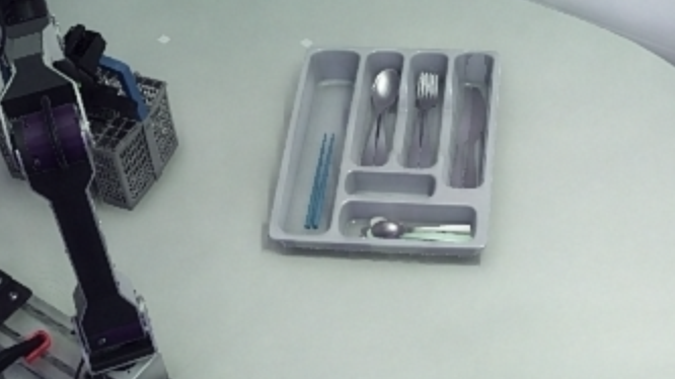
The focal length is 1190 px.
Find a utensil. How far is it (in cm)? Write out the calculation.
Pixel: (396, 230)
Endpoints: (370, 229), (470, 229)
Apparent span = 470 - 370 = 100 px
Actual span ~ 13.2 cm
Depth = focal length * actual span / apparent span = 1190 * 13.2 / 100 = 157.1 cm
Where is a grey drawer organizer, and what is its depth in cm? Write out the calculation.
Pixel: (369, 195)
Endpoints: (286, 142), (494, 155)
Apparent span = sqrt((494 - 286)**2 + (155 - 142)**2) = 208 px
Actual span ~ 28.7 cm
Depth = focal length * actual span / apparent span = 1190 * 28.7 / 208 = 164.2 cm
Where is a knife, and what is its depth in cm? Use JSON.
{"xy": [479, 114], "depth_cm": 172.2}
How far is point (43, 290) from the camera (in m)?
1.587
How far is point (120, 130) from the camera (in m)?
1.663
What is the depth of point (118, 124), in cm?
165.5
